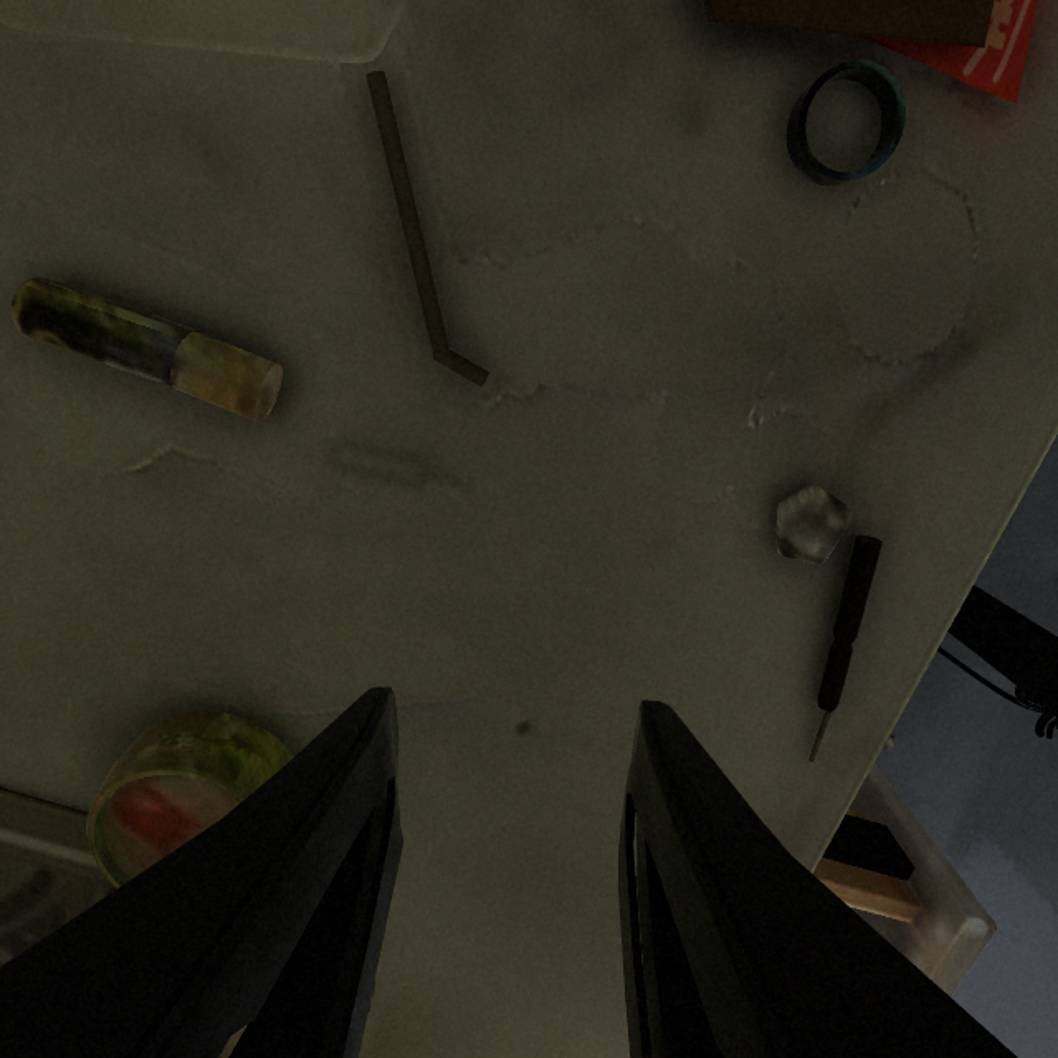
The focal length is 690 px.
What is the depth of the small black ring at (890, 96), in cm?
14.2
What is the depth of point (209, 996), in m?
0.045
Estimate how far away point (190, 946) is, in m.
0.048
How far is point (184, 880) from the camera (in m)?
0.055
